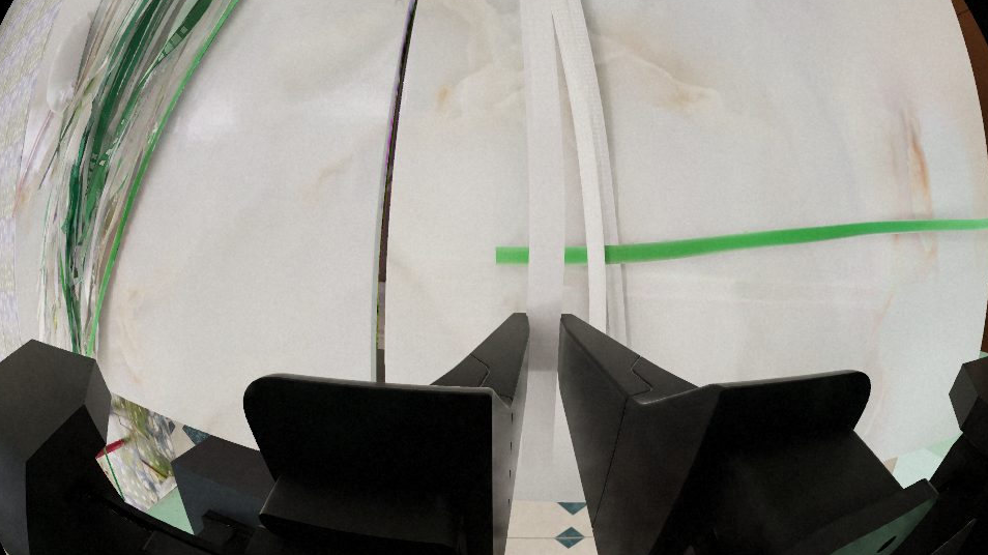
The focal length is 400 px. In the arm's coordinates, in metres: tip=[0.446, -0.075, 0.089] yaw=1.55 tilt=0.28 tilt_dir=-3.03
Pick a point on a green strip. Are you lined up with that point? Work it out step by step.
Green strip: at (185, 29)
Going straight down, the gripper lands at: (530, 289)
Gap right in the image ≈ -0.249 m
Gap up in the image ≈ 0.182 m
Image right, in the arm's axes = (cos(yaw), sin(yaw)) = (cos(1.55), sin(1.55)) = (0.021, 1.000)
Image up, in the arm's axes = (-sin(yaw), cos(yaw)) = (-1.000, 0.021)
Move = gap right × image right + gap up × image up = -0.249 × (0.021, 1.000) + 0.182 × (-1.000, 0.021) = (-0.187, -0.245) m
New position = tip + move = (0.446, -0.075) + (-0.187, -0.245) = (0.259, -0.320) m
Distance to move = √((-0.187)² + (-0.245)²) = 0.308 m
Lined up (within 0.02 m)? 0.308 ≥ 0.02, so no
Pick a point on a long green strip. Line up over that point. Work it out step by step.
Long green strip: at (707, 243)
Going straight down, the gripper lands at: (530, 289)
Gap right in the image ≈ 0.102 m
Gap up in the image ≈ 0.030 m
Image right, in the arm's axes = (cos(yaw), sin(yaw)) = (cos(1.55), sin(1.55)) = (0.021, 1.000)
Image up, in the arm's axes = (-sin(yaw), cos(yaw)) = (-1.000, 0.021)
Move = gap right × image right + gap up × image up = 0.102 × (0.021, 1.000) + 0.030 × (-1.000, 0.021) = (-0.028, 0.103) m
New position = tip + move = (0.446, -0.075) + (-0.028, 0.103) = (0.418, 0.028) m
Distance to move = √((-0.028)² + 0.103²) = 0.107 m
Lined up before moving (within 0.02 m)? 0.107 ≥ 0.02, so no
